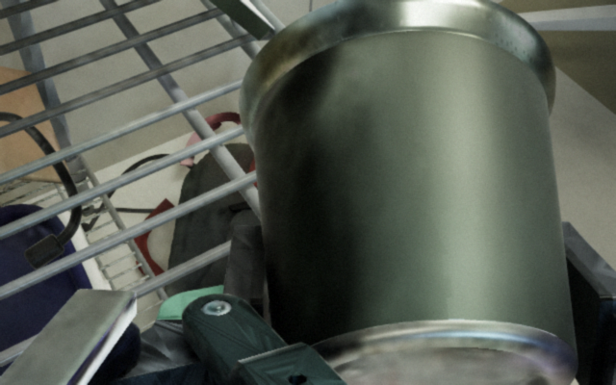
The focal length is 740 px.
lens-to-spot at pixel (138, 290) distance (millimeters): 206
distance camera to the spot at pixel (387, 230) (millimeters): 125
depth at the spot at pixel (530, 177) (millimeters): 137
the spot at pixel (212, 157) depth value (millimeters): 1041
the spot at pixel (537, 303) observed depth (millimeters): 123
